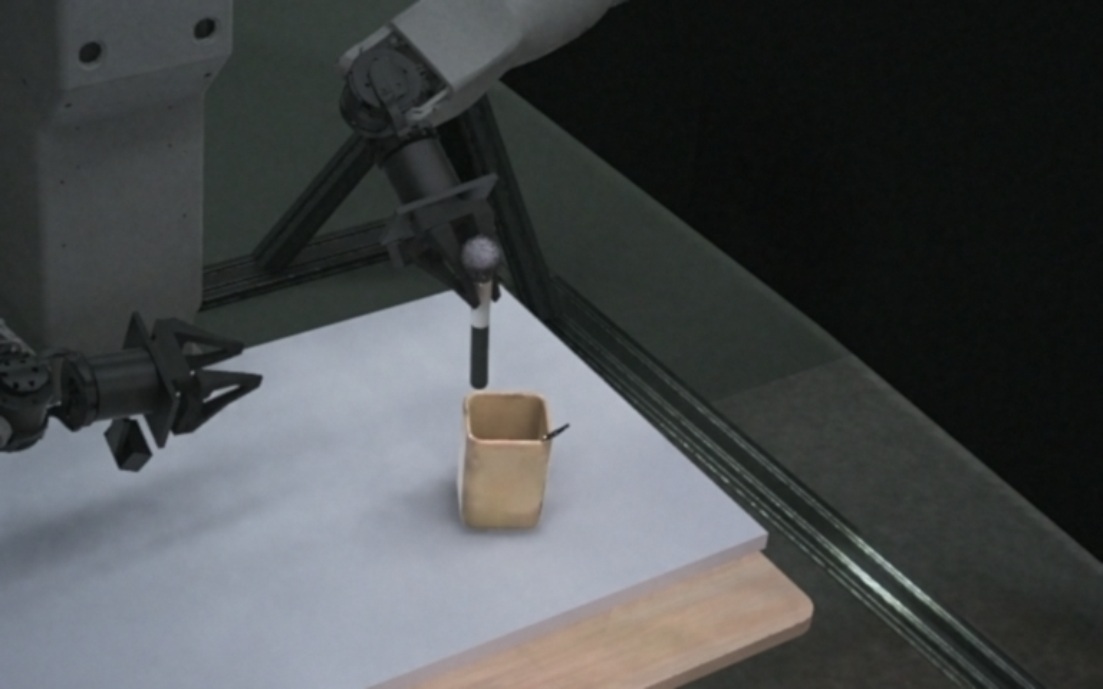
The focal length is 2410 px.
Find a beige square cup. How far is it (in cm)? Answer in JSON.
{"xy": [503, 445], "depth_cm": 221.5}
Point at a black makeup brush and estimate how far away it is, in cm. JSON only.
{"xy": [486, 256], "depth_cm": 210.2}
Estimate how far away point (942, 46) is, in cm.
341.0
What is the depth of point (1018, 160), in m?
3.342
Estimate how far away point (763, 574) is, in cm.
229.4
